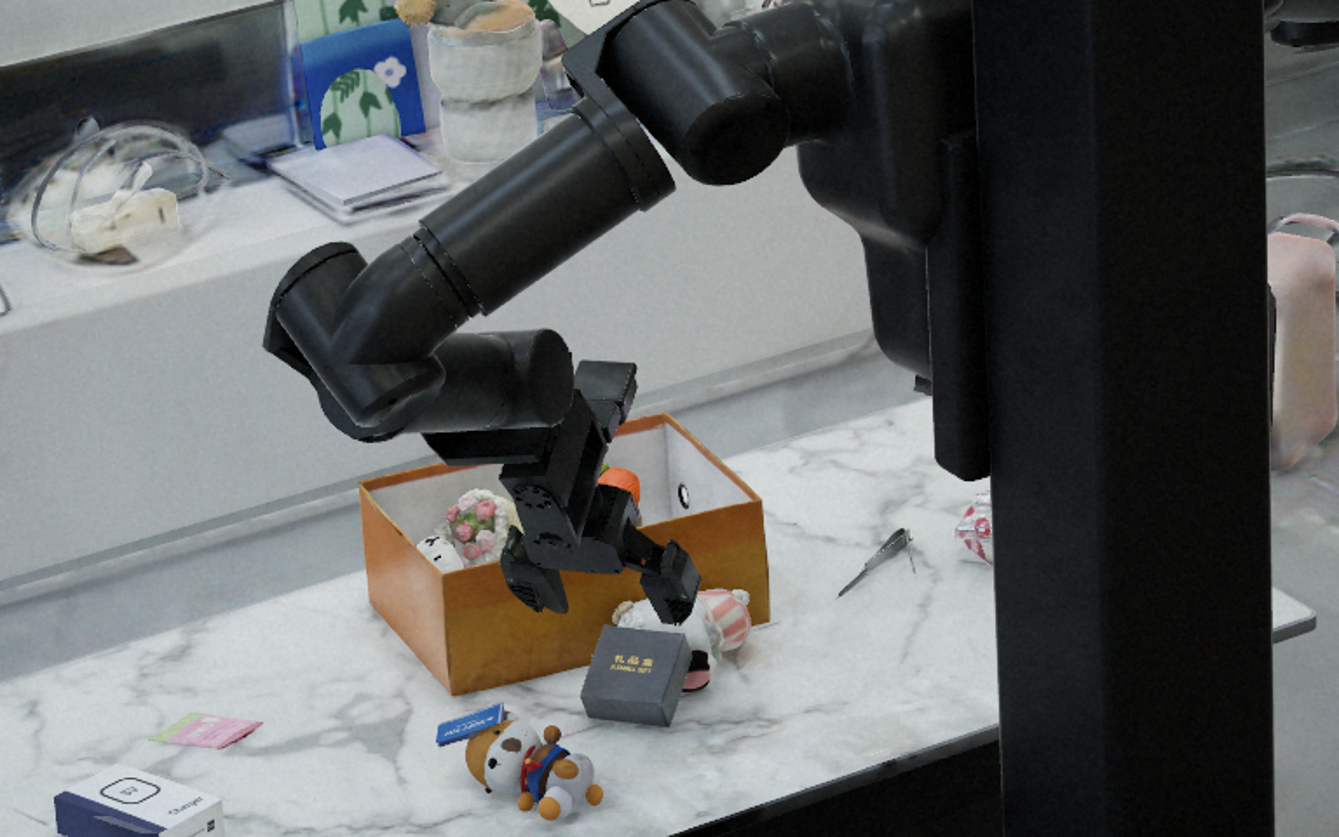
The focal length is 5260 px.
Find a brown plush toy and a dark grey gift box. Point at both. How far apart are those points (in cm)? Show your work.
Brown plush toy: at (557, 789), depth ≈ 418.5 cm
Dark grey gift box: at (621, 684), depth ≈ 432.2 cm
Gap across the image ≈ 9.1 cm
Depth gap = 432.2 - 418.5 = 13.7 cm
Distance = √(gap across the image² + depth gap²) = √(9.1² + 13.7²) = 16.4 cm
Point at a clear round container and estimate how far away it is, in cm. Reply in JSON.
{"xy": [159, 206], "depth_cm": 561.0}
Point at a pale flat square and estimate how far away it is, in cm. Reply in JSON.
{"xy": [358, 176], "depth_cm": 571.1}
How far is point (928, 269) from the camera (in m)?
3.832
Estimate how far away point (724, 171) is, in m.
3.760
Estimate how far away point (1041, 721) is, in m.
3.897
